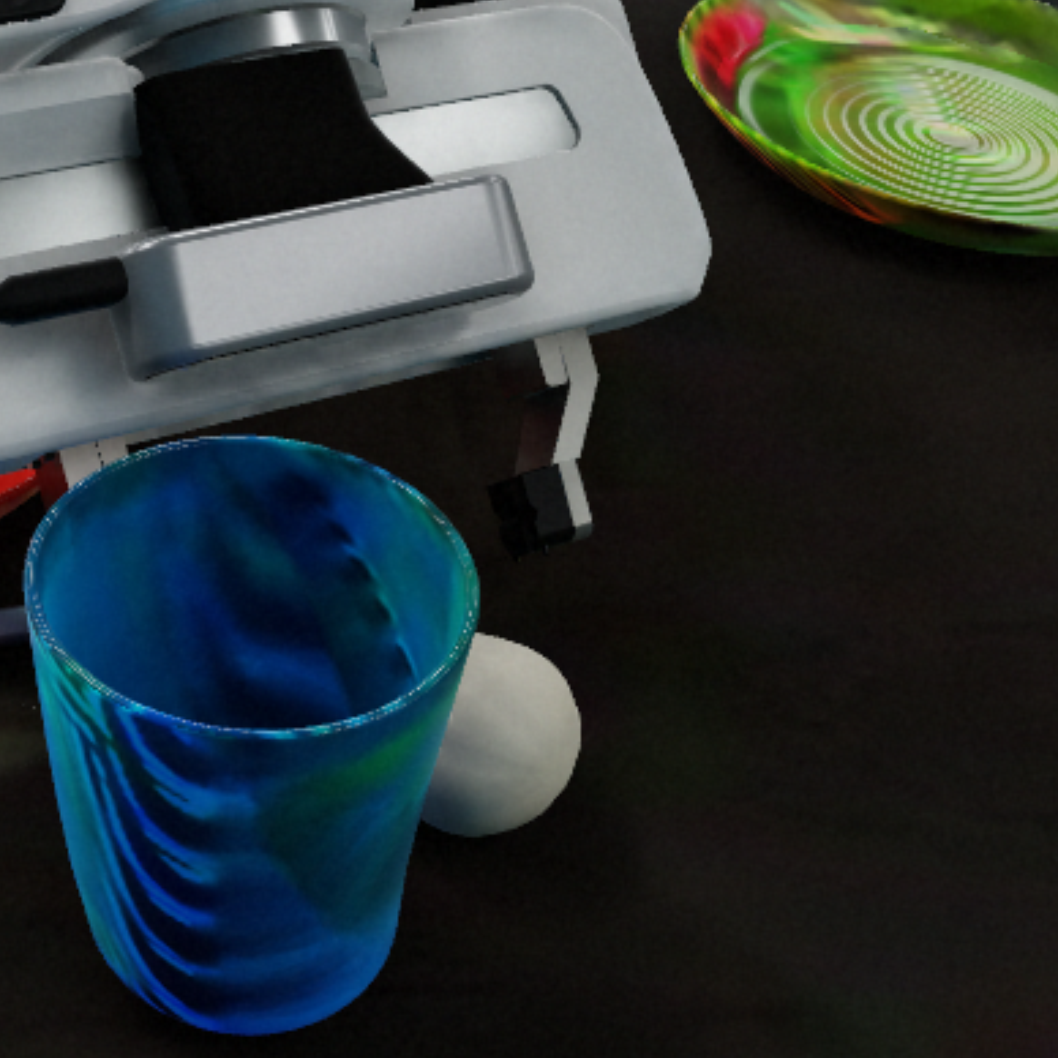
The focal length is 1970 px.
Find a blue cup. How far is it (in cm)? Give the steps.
Position in the image: (252, 726)
Edge pixels: (143, 1000), (291, 439)
Span in pixels = √((291 - 143)² + (1000 - 439)²) = 580 px
Real span ≈ 10.2 cm
Depth = focal length · real span / span in pixels = 1970 · 10.2 / 580 = 34.6 cm
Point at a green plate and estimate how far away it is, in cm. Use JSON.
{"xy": [895, 137], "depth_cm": 66.2}
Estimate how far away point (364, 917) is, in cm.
34.1
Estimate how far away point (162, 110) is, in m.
0.391
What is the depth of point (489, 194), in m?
0.402
